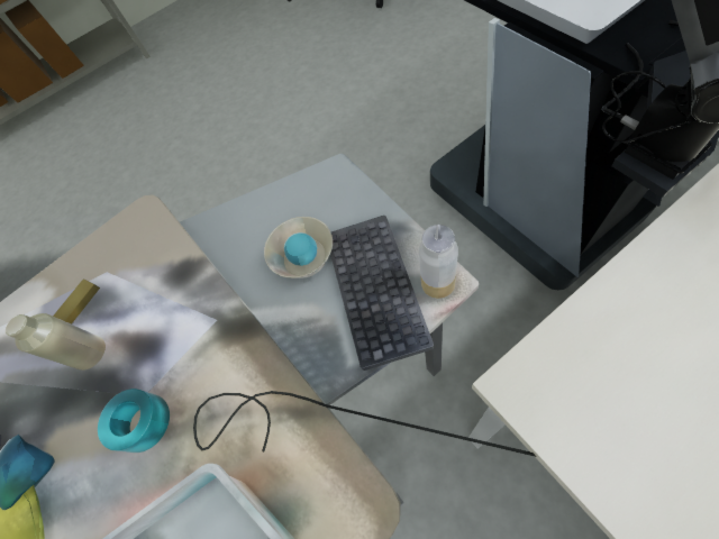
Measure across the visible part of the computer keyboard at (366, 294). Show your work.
Real span ≈ 12.7 cm
Endpoints: (343, 302), (409, 281)
Apparent span = √((409 − 343)² + (302 − 281)²) = 69 px
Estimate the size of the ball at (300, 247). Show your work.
Real span ≈ 6.4 cm
Endpoints: (300, 232), (300, 266)
Apparent span = 266 − 232 = 34 px
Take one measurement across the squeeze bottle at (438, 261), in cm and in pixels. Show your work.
Real span ≈ 5.9 cm
Endpoints: (419, 261), (457, 261)
Apparent span = 457 − 419 = 38 px
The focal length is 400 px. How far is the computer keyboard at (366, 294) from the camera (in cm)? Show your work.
Distance = focal length × real span / apparent span = 400 × 12.7 / 69 = 73.6 cm
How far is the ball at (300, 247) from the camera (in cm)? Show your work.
Distance = focal length × real span / apparent span = 400 × 6.4 / 34 = 75.3 cm
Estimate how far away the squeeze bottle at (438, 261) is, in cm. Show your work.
Distance = focal length × real span / apparent span = 400 × 5.9 / 38 = 62.1 cm
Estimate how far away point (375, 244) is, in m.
0.784
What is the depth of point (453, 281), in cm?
69.7
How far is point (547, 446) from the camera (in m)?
0.526
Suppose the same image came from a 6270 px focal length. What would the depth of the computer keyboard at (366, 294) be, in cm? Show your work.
Distance = focal length × real span / apparent span = 6270 × 12.7 / 69 = 1154.0 cm
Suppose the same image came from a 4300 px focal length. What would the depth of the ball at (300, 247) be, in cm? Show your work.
Distance = focal length × real span / apparent span = 4300 × 6.4 / 34 = 809.4 cm
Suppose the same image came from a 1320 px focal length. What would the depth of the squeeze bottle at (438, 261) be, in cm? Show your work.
Distance = focal length × real span / apparent span = 1320 × 5.9 / 38 = 204.9 cm
